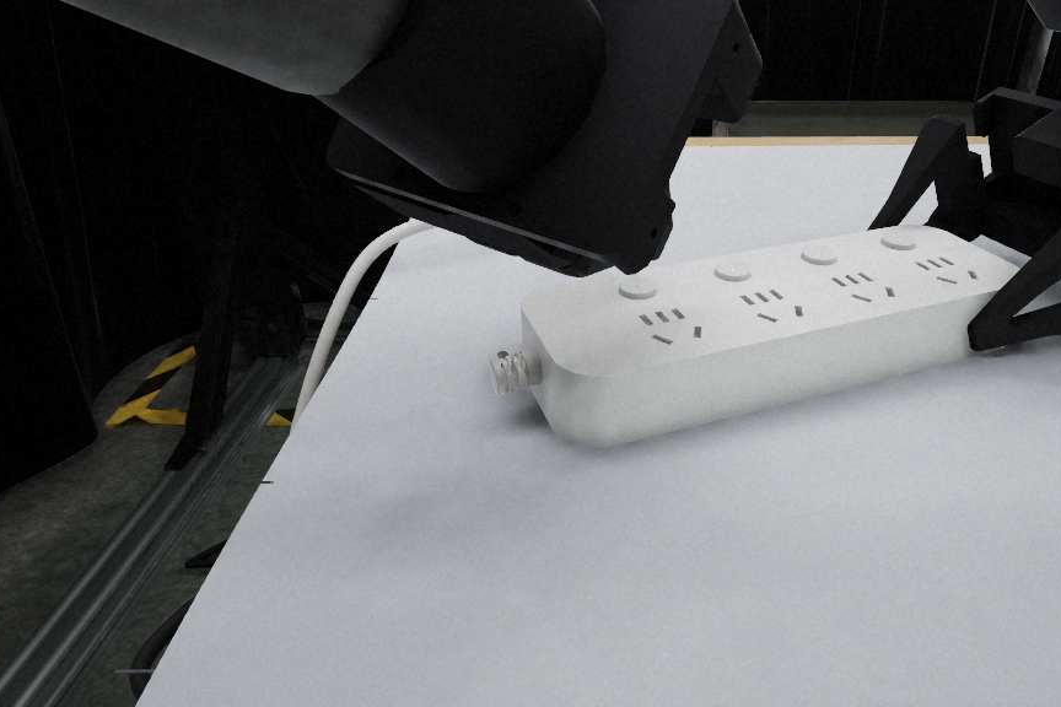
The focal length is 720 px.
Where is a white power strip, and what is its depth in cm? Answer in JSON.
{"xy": [669, 367], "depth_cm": 23.5}
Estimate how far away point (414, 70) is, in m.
0.129
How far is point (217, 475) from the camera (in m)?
1.161
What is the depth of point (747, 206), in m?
0.439
